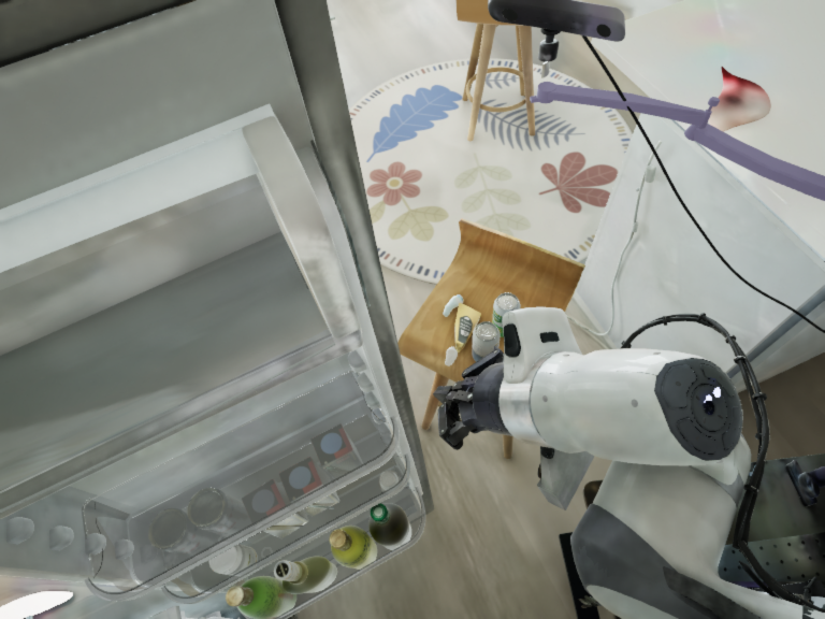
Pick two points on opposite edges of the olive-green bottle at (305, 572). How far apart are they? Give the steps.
Physical size ≈ 6.7 cm
Opposite edges: (304, 558), (308, 593)
Apparent size = √((308 − 304)² + (593 − 558)²) = 35 px
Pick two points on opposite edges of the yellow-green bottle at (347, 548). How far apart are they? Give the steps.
Physical size ≈ 7.6 cm
Opposite edges: (334, 557), (369, 536)
Apparent size = √((369 − 334)² + (557 − 536)²) = 41 px
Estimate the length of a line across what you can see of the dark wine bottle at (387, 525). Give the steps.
Physical size ≈ 7.3 cm
Opposite edges: (370, 534), (407, 516)
Apparent size = √((407 − 370)² + (534 − 516)²) = 41 px
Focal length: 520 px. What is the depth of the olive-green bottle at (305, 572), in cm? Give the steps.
Distance from the camera = focal length × physical size ÷ apparent size = 520 × 6.7 ÷ 35 = 99.5 cm
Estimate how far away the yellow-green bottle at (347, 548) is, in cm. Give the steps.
Distance from the camera = focal length × physical size ÷ apparent size = 520 × 7.6 ÷ 41 = 96.4 cm
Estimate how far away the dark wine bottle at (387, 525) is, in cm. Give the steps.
Distance from the camera = focal length × physical size ÷ apparent size = 520 × 7.3 ÷ 41 = 92.6 cm
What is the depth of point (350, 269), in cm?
39.0
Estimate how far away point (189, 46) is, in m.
0.253
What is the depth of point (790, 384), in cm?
182.8
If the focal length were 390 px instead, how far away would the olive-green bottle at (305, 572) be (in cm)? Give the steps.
Distance from the camera = focal length × physical size ÷ apparent size = 390 × 6.7 ÷ 35 = 74.7 cm
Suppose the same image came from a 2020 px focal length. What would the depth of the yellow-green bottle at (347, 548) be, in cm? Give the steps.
Distance from the camera = focal length × physical size ÷ apparent size = 2020 × 7.6 ÷ 41 = 374.4 cm
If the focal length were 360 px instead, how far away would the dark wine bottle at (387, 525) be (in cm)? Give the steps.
Distance from the camera = focal length × physical size ÷ apparent size = 360 × 7.3 ÷ 41 = 64.1 cm
